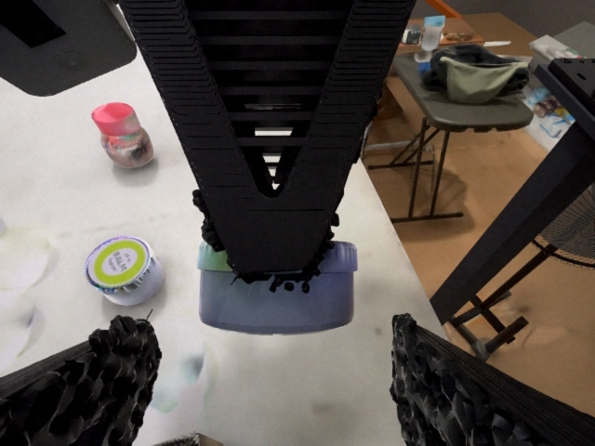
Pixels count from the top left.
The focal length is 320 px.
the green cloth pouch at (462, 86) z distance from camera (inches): 50.7
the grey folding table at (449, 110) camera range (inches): 52.0
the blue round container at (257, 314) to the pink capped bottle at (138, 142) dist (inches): 10.3
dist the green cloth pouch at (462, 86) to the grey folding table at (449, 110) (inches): 3.8
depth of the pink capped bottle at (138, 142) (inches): 10.8
